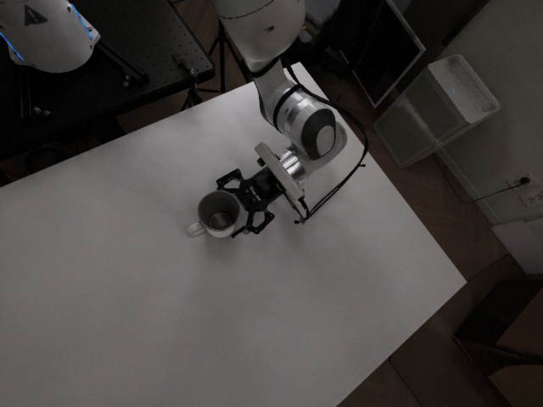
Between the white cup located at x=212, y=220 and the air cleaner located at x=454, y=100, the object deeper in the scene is the air cleaner.
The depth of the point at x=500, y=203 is 61.5 inches.
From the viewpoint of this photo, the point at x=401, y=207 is 28.7 inches away.
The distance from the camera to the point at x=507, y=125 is 52.9 inches.
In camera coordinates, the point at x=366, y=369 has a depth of 23.3 inches.
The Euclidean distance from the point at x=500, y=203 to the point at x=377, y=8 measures 53.1 inches.
